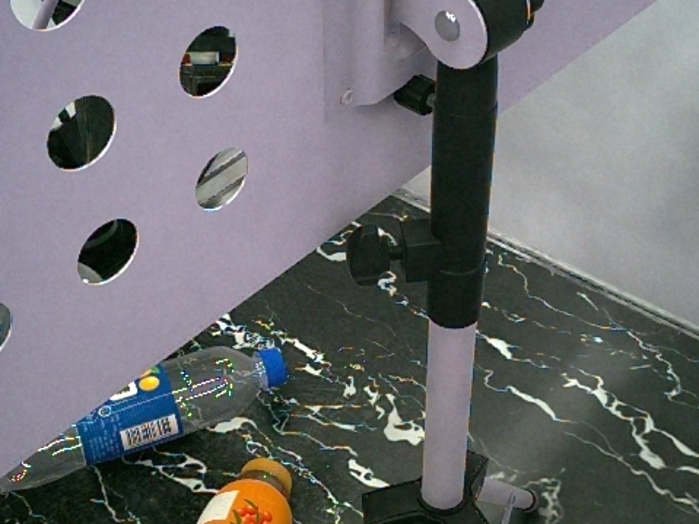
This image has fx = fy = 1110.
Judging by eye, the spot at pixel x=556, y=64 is 472 millimetres from the camera.
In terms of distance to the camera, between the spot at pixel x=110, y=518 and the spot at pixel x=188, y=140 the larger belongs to the spot at pixel x=110, y=518.
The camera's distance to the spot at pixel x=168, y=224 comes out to 332 millimetres.
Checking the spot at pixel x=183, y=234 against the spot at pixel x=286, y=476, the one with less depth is the spot at pixel x=183, y=234.
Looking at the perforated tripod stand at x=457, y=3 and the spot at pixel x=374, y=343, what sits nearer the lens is the perforated tripod stand at x=457, y=3.
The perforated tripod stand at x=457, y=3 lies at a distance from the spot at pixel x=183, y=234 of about 108 millimetres.
